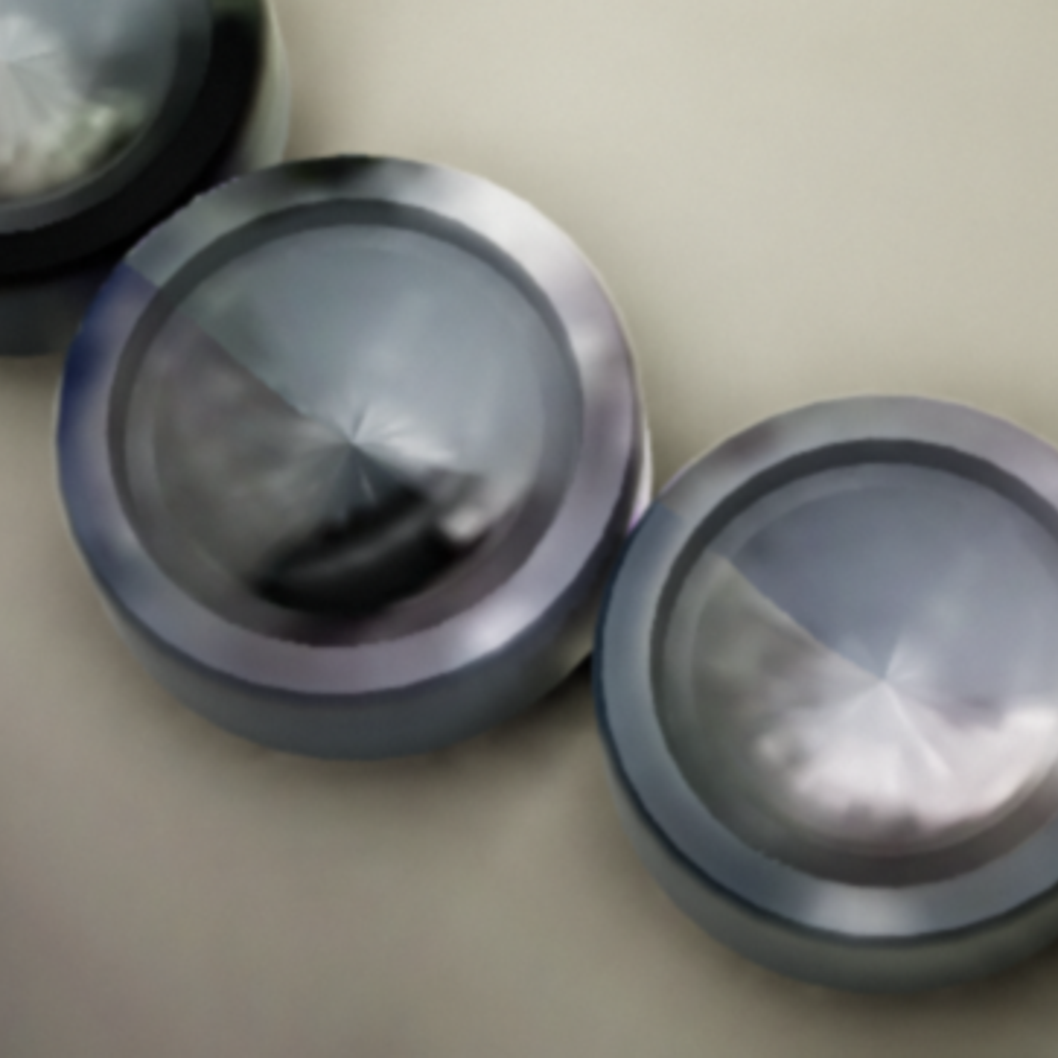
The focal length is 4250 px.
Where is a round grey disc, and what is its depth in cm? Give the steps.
Location: (843, 686)
Opposite edges: (886, 393), (886, 993)
Apparent size = 993 - 393 = 600 px
Real size ≈ 5.7 cm
Depth = focal length × real size / apparent size = 4250 × 5.7 / 600 = 40.4 cm
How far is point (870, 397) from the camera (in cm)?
41.0
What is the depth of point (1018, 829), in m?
0.399
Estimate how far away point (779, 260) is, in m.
0.440
